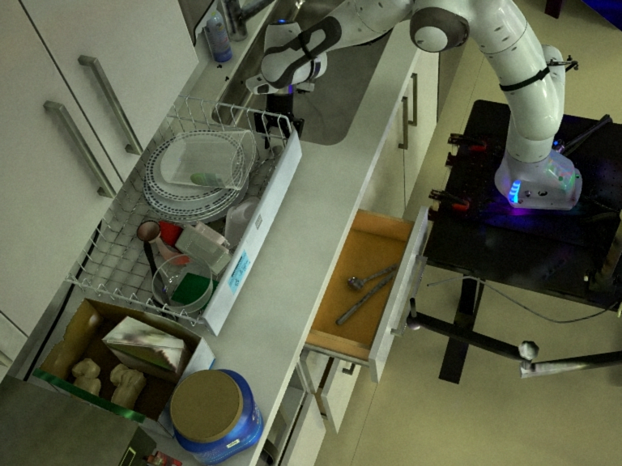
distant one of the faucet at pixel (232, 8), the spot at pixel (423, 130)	spot at pixel (423, 130)
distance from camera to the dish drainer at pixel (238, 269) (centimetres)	165
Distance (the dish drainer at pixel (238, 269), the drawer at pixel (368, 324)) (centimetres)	39
